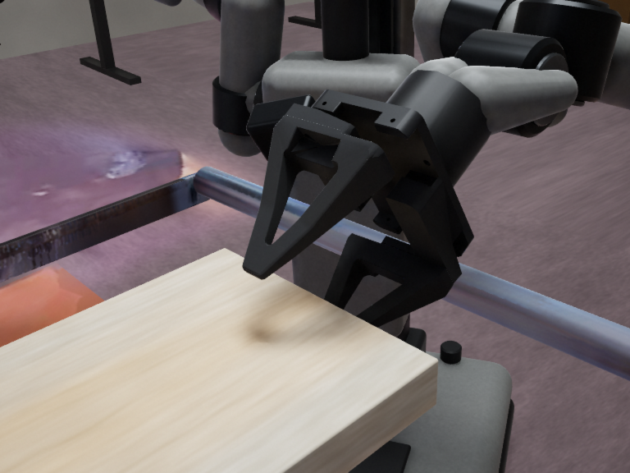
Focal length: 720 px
- Could you figure out which of the spot at pixel (34, 314) and the spot at pixel (295, 402) is farther away?
- I think the spot at pixel (34, 314).
- Which one is more distant from the lens: the spot at pixel (17, 270) or the spot at pixel (415, 400)?
- the spot at pixel (17, 270)
- Guess how far the spot at pixel (341, 243) is from the lens.
- Roughly 48.9 cm.
- Depth estimate for the spot at pixel (381, 113), please.
- Estimated at 34.4 cm.
- Give me the direct distance from the spot at pixel (381, 113) to the spot at pixel (295, 402).
- It's about 14.0 cm.
- distance the spot at pixel (352, 186) and the spot at pixel (17, 270)
- It's about 30.7 cm.
- In the actual world, the spot at pixel (34, 314) is how far from the spot at pixel (341, 243)?
- roughly 164.8 cm
